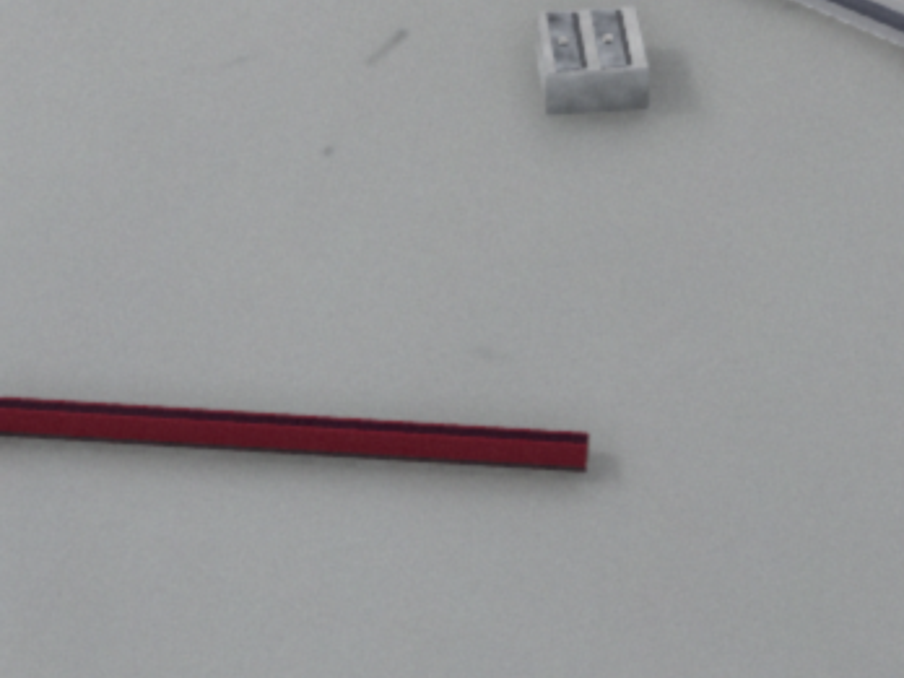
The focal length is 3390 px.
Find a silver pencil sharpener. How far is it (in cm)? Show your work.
Position in the image: (572, 61)
Edge pixels: (538, 63), (646, 57)
Apparent size = √((646 − 538)² + (63 − 57)²) = 108 px
Physical size ≈ 2.6 cm
Depth = focal length × physical size ÷ apparent size = 3390 × 2.6 ÷ 108 = 81.6 cm
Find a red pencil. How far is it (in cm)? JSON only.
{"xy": [388, 448], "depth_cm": 70.6}
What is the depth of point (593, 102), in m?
0.801
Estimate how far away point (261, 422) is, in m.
0.706
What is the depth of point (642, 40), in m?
0.806
